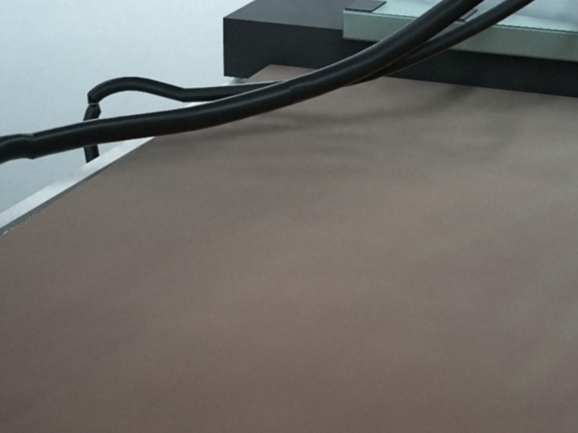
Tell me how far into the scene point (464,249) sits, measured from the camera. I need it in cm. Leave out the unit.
62.9
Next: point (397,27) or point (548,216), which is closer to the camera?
point (548,216)
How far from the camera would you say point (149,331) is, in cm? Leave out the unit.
56.7
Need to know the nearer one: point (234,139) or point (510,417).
point (510,417)
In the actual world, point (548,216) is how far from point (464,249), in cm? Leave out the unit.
4.5
